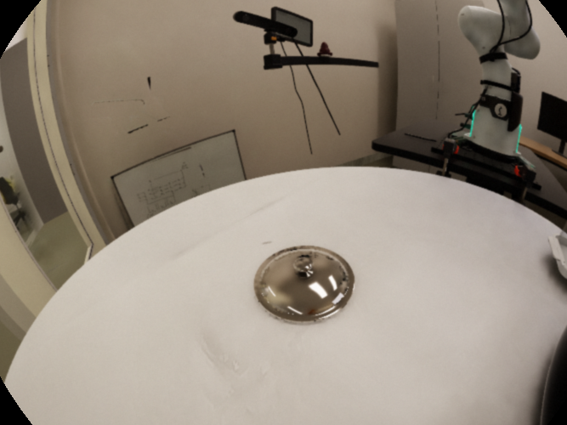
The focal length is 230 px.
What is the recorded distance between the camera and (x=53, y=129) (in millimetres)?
689

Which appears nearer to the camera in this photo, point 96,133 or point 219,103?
point 96,133

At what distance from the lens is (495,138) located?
37.3cm

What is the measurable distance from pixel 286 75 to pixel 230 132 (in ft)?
2.08

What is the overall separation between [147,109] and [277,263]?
1.43m

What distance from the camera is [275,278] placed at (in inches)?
7.90

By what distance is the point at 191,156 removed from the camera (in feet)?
4.69

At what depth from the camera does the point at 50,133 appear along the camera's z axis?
25.58 inches

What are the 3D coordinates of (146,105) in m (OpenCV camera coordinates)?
(-0.850, -0.663, 1.130)

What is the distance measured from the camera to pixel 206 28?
3.580 feet

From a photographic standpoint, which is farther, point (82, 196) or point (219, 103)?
point (219, 103)

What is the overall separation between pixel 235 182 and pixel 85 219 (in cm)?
108.1

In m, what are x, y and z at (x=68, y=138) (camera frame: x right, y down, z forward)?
(-1.257, -0.441, 0.858)

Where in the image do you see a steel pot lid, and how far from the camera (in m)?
[303,299], 0.179 m

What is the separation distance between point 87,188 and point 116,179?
0.21 metres

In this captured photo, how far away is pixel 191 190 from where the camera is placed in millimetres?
1509

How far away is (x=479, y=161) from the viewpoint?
37.8cm

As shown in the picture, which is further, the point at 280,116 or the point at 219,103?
the point at 280,116
